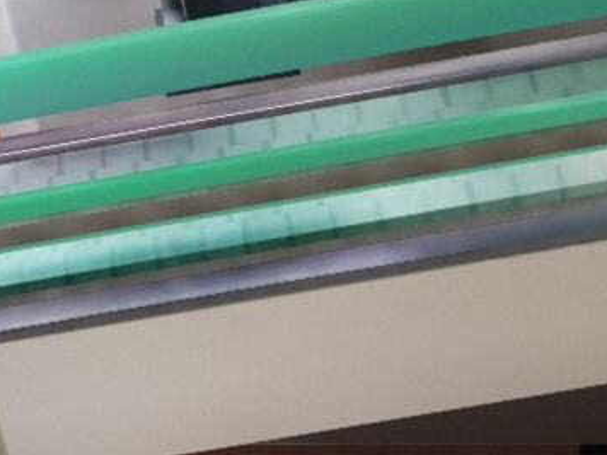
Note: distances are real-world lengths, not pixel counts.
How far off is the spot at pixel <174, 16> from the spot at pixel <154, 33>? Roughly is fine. about 0.2 m
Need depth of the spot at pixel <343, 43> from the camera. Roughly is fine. about 1.9 m
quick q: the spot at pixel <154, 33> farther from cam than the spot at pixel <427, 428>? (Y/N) N
